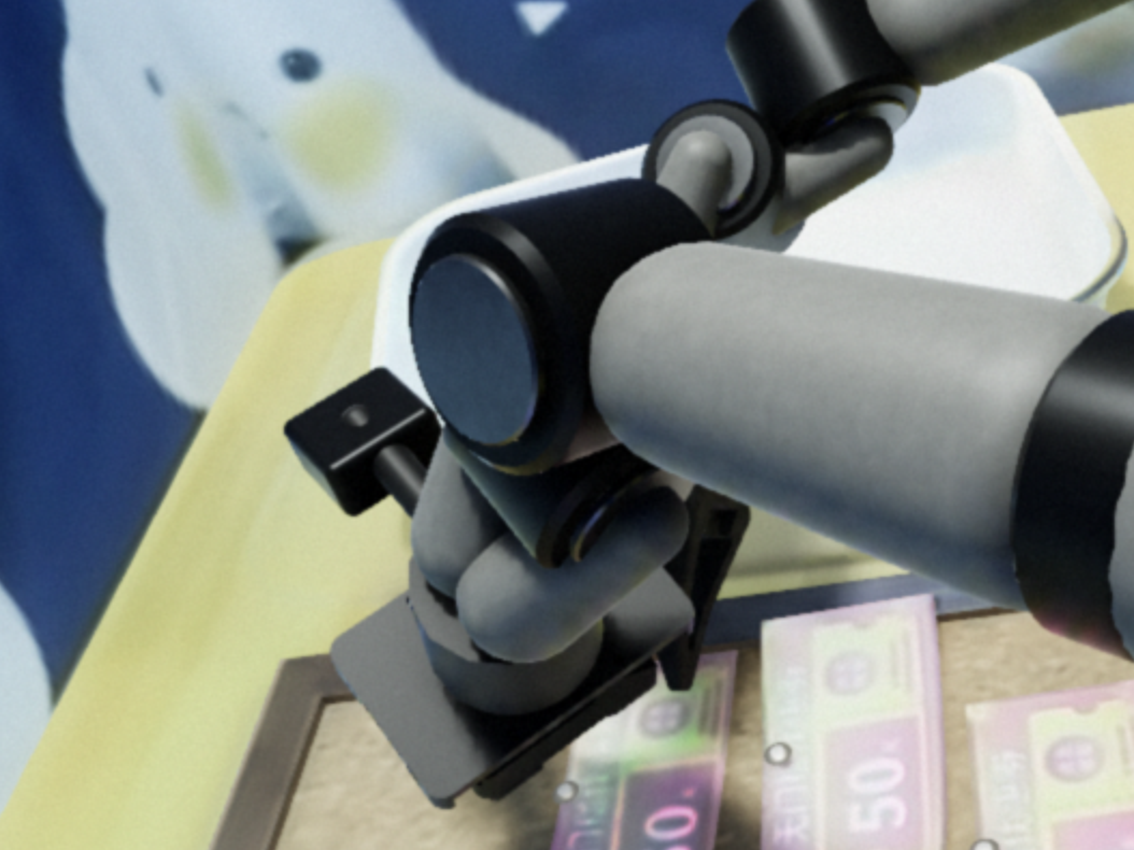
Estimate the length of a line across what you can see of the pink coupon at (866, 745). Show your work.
Physical size ≈ 7.1 cm
Opposite edges: (761, 745), (944, 745)
Size in the image = 944 − 761 = 183 px
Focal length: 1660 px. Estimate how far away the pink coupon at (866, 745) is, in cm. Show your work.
Distance = focal length × physical size ÷ size in the image = 1660 × 7.1 ÷ 183 = 64.4 cm
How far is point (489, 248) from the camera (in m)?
0.38
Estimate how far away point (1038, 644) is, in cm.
63.7
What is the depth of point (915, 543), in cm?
31.4
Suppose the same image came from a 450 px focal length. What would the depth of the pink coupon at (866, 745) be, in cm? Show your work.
Distance = focal length × physical size ÷ size in the image = 450 × 7.1 ÷ 183 = 17.5 cm
